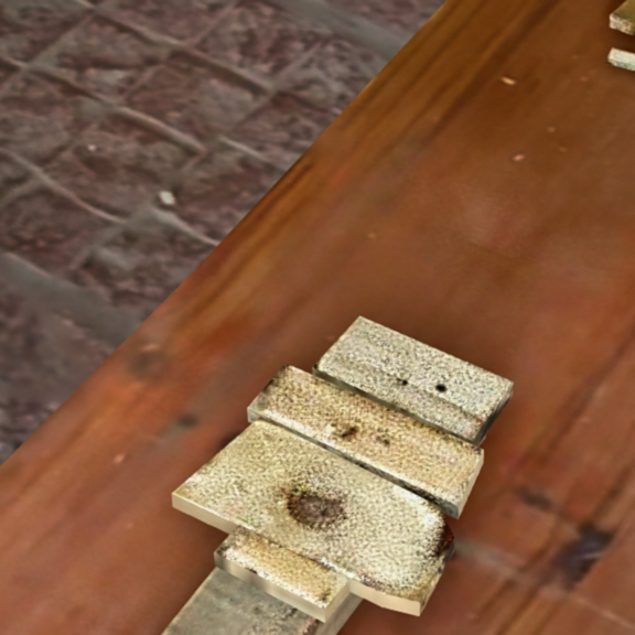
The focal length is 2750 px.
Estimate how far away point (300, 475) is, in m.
1.049
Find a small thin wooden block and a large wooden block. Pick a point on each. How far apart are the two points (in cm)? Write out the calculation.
Small thin wooden block: pixel (247, 545), depth ≈ 102.7 cm
Large wooden block: pixel (372, 513), depth ≈ 103.5 cm
Offset across the image ≈ 4.8 cm
Depth offset = 103.5 - 102.7 = 0.8 cm
Distance = sqrt(offset across the image^2 + depth offset^2) = sqrt(4.8^2 + 0.8^2) = 4.9 cm
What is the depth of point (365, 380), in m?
1.079
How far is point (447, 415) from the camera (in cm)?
106.6
